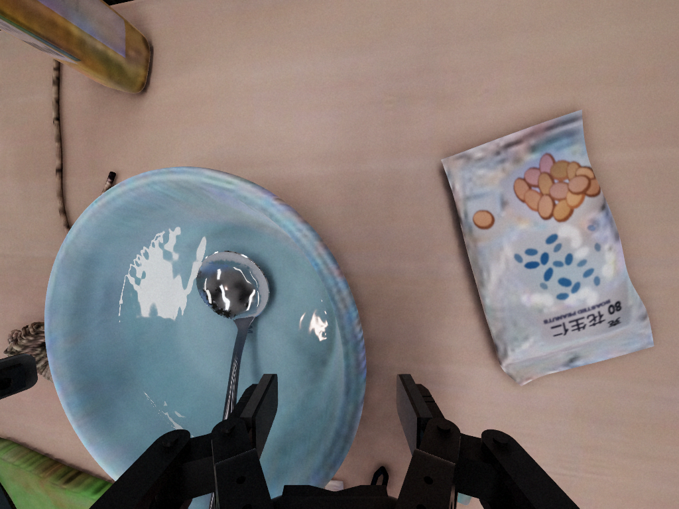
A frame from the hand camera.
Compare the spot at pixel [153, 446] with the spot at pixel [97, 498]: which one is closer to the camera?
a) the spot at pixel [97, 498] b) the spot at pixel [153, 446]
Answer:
b)
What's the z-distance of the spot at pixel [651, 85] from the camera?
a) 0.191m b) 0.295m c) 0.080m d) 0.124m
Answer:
a)
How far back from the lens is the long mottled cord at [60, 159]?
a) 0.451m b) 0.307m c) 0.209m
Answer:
b)
